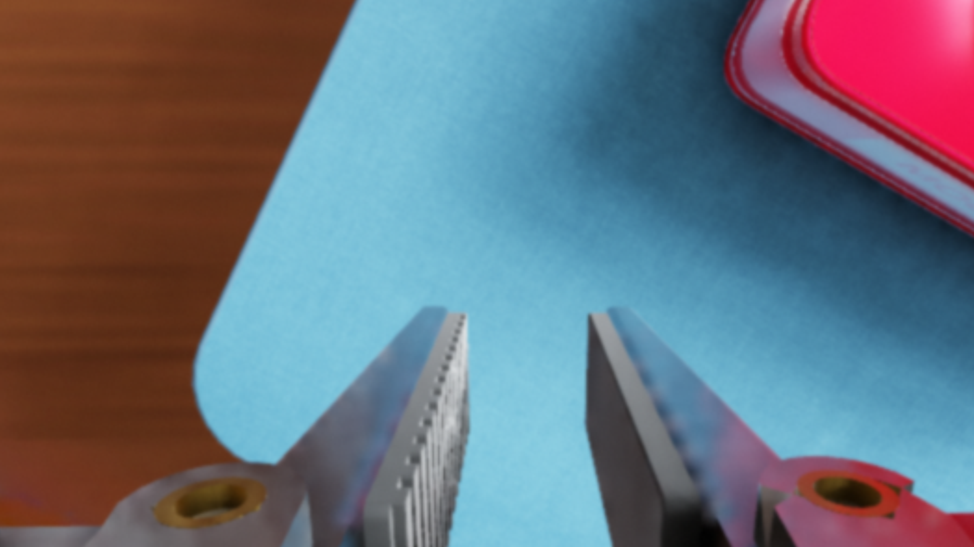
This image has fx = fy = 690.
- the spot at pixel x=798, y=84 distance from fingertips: 5.1 in
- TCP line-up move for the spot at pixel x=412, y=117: left by 1.5 in, then up by 1.7 in
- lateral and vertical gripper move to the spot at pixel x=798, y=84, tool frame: right by 3.0 in, then up by 2.0 in
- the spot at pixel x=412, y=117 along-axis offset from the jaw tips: 5.6 in
